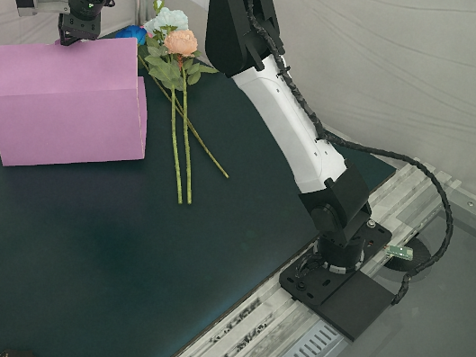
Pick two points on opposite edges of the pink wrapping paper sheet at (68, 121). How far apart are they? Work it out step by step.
True size ~ 21.1 cm
Opposite edges: (65, 45), (71, 162)
Size in the image = sqrt((71 - 65)**2 + (162 - 45)**2) = 117 px
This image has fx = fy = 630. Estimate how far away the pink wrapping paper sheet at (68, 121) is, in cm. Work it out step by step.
Depth = focal length * true size / size in the image = 630 * 21.1 / 117 = 113.6 cm
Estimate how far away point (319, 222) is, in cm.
87.5
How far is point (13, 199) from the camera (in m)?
1.065
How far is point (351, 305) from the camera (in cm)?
89.0
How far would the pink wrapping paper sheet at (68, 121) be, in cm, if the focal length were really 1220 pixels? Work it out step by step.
Depth = focal length * true size / size in the image = 1220 * 21.1 / 117 = 220.0 cm
